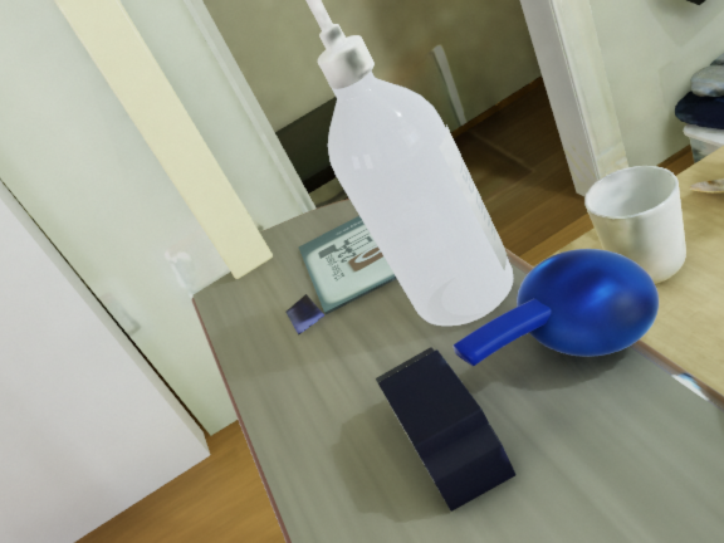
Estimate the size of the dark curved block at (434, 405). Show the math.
Actual size ≈ 10.0 cm
Edges: (408, 359), (484, 492)
Size in the image = √((484 - 408)² + (492 - 359)²) = 153 px
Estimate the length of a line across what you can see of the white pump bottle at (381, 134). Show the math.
Actual size ≈ 23.7 cm
Edges: (321, 32), (487, 313)
Size in the image = √((487 - 321)² + (313 - 32)²) = 326 px
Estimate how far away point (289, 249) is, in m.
0.76
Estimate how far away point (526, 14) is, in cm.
202.7
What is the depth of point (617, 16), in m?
1.99
